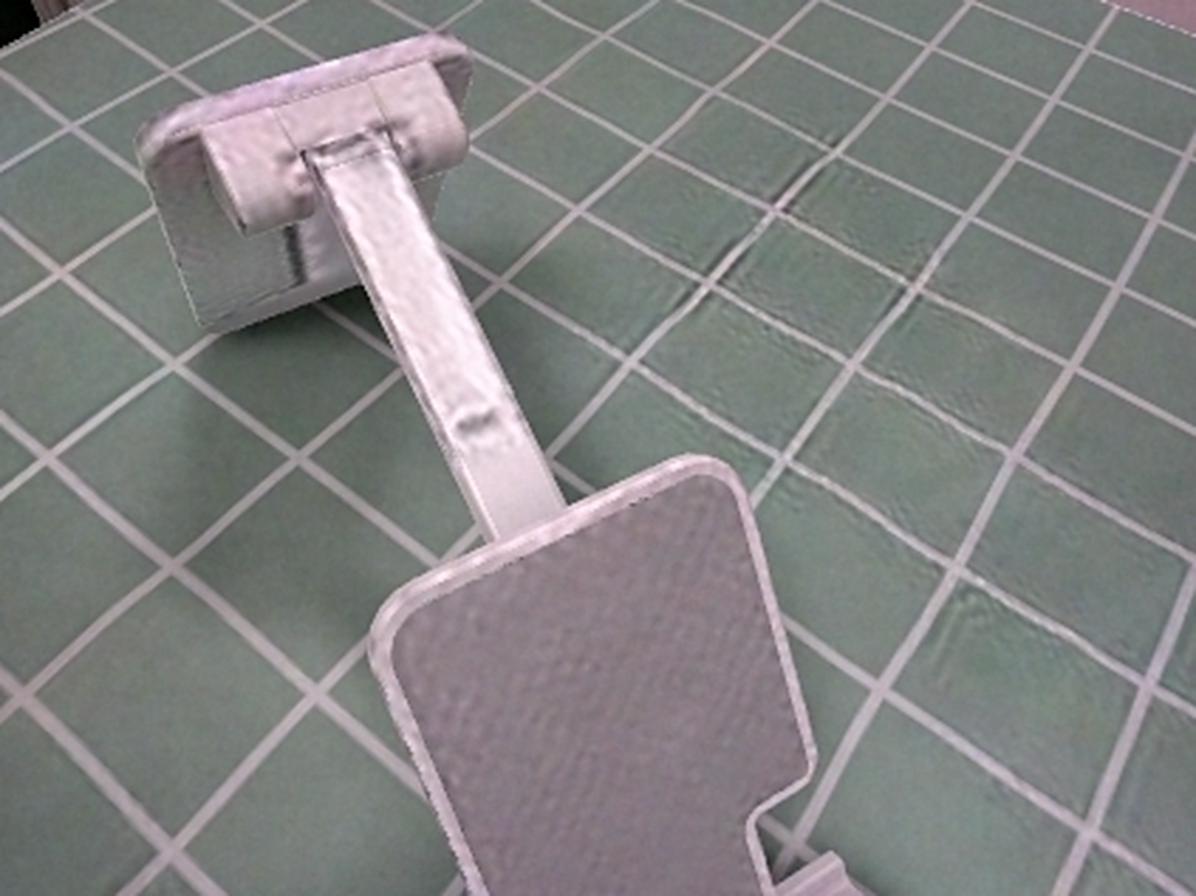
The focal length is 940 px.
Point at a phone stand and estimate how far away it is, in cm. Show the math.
Location: (657, 708)
Endpoints: (378, 610), (709, 455)
Size in pixels = √((709 - 378)² + (610 - 455)²) = 365 px
Real size ≈ 5.7 cm
Depth = focal length × real size / size in pixels = 940 × 5.7 / 365 = 14.7 cm
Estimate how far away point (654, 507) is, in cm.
14.9
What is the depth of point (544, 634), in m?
0.145
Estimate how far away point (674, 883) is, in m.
0.164
